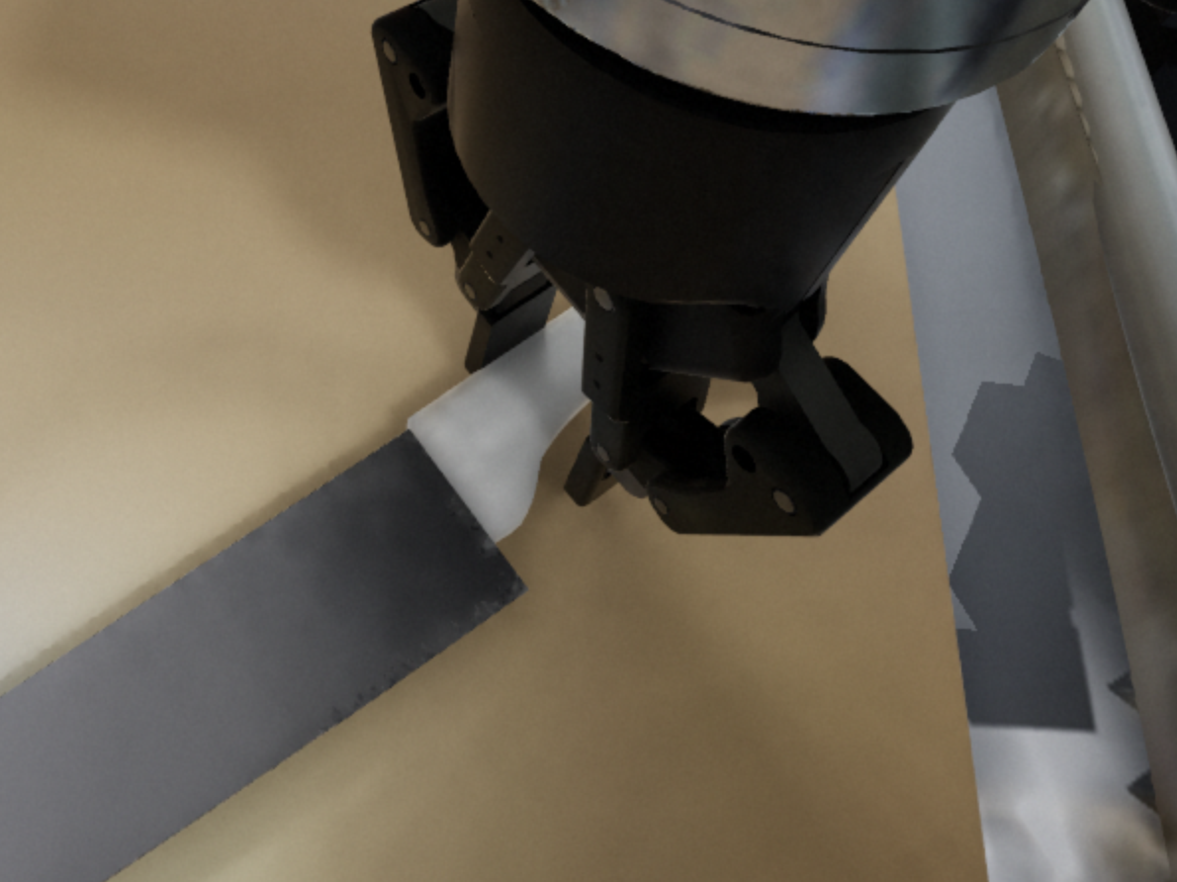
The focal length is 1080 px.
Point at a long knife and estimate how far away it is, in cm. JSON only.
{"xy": [26, 805], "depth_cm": 22.2}
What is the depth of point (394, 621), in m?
0.253
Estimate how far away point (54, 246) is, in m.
0.296
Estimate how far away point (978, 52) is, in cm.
11.3
